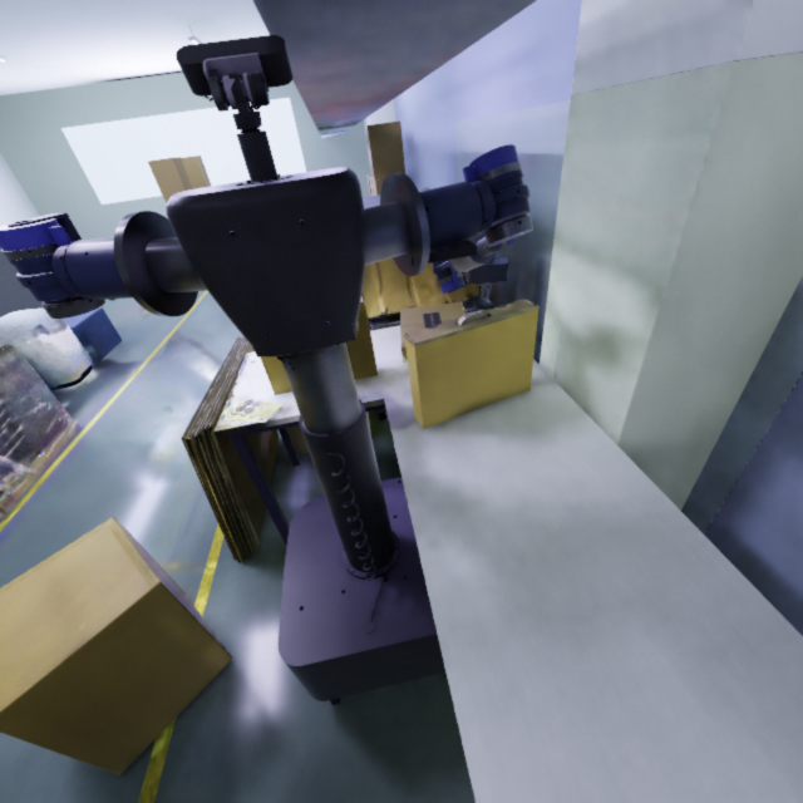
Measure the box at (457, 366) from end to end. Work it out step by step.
Real span ≈ 42.5 cm
Edge pixels: (410, 382), (535, 342)
Span in pixels = √((535 − 410)² + (382 − 342)²) = 131 px
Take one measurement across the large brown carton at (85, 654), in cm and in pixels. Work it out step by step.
Real span ≈ 66.9 cm
Edge pixels: (15, 578), (159, 734)
Span in pixels = √((159 − 15)² + (734 − 578)²) = 212 px
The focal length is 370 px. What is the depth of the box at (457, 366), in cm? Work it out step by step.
Depth = focal length × real span ÷ span in pixels = 370 × 42.5 ÷ 131 = 120.0 cm
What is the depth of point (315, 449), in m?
0.854
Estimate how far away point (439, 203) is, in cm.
65.3
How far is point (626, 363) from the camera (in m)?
0.947
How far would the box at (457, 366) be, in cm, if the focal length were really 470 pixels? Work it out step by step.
Depth = focal length × real span ÷ span in pixels = 470 × 42.5 ÷ 131 = 152.5 cm
